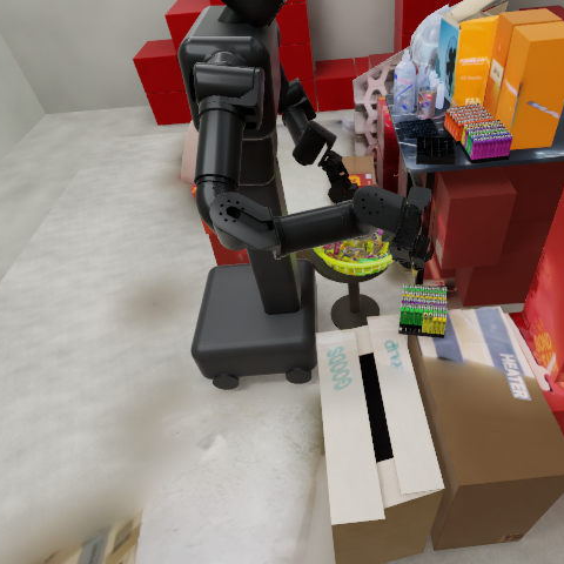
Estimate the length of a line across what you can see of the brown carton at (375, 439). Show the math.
Real span: about 24.8 cm
Opposite edges: (324, 444), (431, 435)
Span in the image = sqrt((431 - 324)^2 + (444 - 435)^2) = 107 px
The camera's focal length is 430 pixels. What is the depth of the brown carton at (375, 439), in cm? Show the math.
Distance = focal length * real span / span in the image = 430 * 24.8 / 107 = 99.7 cm
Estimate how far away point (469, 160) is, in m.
1.378
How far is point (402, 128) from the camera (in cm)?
155.1
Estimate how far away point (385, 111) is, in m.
2.201
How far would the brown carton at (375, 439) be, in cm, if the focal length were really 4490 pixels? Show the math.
Distance = focal length * real span / span in the image = 4490 * 24.8 / 107 = 1040.7 cm
